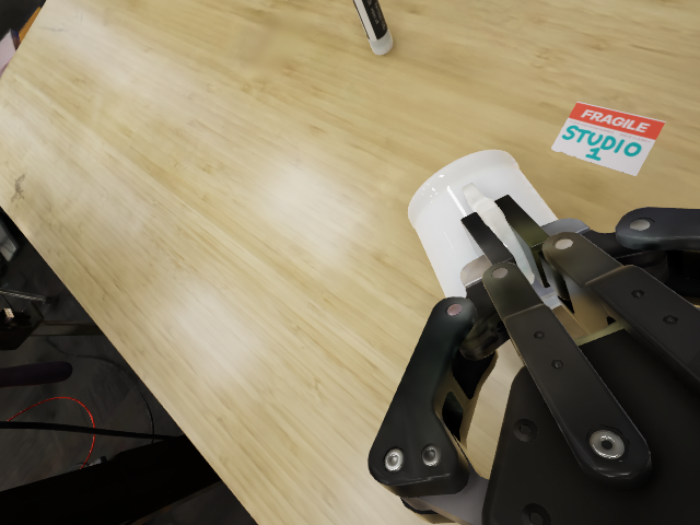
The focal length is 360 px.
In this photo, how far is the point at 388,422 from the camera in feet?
0.316

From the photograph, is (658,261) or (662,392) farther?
(658,261)

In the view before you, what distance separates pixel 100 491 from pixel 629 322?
0.527 metres

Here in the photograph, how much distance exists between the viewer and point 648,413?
0.229ft

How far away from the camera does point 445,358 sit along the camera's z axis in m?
0.102

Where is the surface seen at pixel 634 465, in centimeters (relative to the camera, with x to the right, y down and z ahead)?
(4.9, 3.5, 6.1)

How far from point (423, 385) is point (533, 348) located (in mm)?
30

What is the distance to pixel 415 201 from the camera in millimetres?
198

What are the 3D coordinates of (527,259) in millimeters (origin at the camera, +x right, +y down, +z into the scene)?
(67, -1, 132)

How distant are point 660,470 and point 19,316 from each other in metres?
0.459

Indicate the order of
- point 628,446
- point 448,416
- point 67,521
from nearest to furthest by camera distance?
1. point 628,446
2. point 448,416
3. point 67,521

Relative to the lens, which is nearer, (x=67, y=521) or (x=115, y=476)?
(x=67, y=521)

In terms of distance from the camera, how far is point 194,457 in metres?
0.519

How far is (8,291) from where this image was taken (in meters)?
1.476

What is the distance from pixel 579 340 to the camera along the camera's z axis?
8.8 cm

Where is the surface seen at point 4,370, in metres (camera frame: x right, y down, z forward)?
(-0.357, 0.112, 0.374)

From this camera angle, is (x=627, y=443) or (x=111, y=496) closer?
(x=627, y=443)

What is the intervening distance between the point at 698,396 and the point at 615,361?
0.015m

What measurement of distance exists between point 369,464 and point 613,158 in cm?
23.6

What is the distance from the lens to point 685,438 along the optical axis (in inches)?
2.53

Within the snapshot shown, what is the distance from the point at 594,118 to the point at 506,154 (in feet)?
0.303

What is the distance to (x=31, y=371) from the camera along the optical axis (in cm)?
39.3

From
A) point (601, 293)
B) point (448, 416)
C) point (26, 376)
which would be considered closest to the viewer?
point (601, 293)
